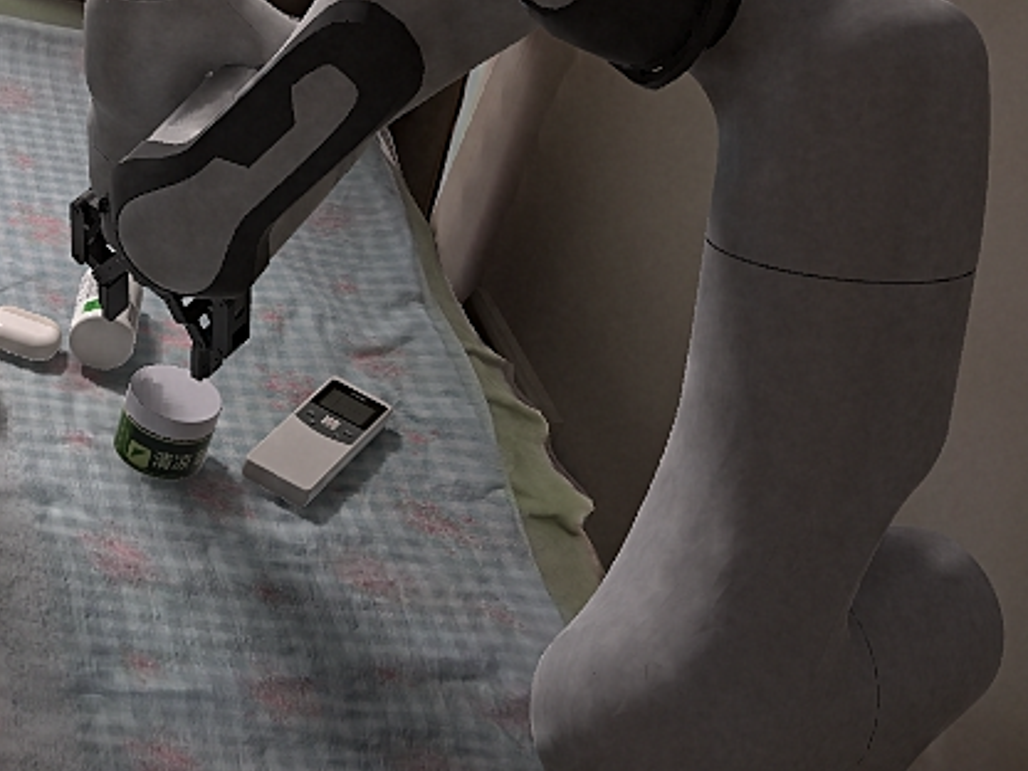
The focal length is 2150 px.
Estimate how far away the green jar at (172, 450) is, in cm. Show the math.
True size ≈ 6.5 cm
Edges: (116, 433), (204, 460)
Size in pixels = √((204 − 116)² + (460 − 433)²) = 92 px
Depth = focal length × true size ÷ size in pixels = 2150 × 6.5 ÷ 92 = 151.9 cm
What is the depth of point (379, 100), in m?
1.057
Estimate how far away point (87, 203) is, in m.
1.426
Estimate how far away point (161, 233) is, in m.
1.173
